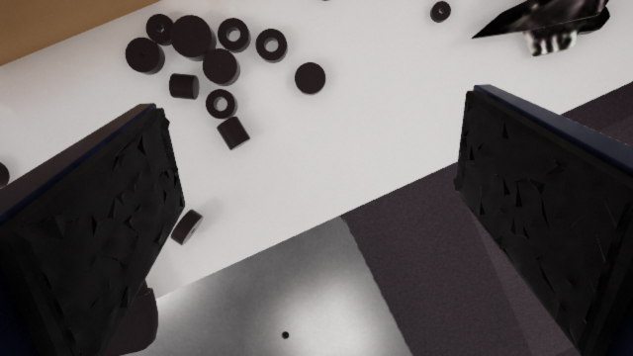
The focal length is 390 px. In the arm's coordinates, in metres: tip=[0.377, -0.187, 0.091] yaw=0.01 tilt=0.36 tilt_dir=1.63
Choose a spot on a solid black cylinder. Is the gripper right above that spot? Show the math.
Solid black cylinder: at (226, 64)
Going straight down, the gripper lands at: (318, 146)
Error right in the picture ≈ -0.054 m
Error up in the picture ≈ 0.055 m
Picture right, in the arm's axes = (cos(yaw), sin(yaw)) = (cos(0.01), sin(0.01)) = (1.000, 0.010)
Picture up, in the arm's axes = (-sin(yaw), cos(yaw)) = (-0.010, 1.000)
Move = error right × picture right + error up × picture up = -0.054 × (1.000, 0.010) + 0.055 × (-0.010, 1.000) = (-0.055, 0.054) m
Target = tip + move = (0.377, -0.187) + (-0.055, 0.054) = (0.322, -0.133) m
Length of the move = √((-0.055)² + 0.054²) = 0.077 m
Lined up (within 0.02 m)? 0.077 ≥ 0.02, so no
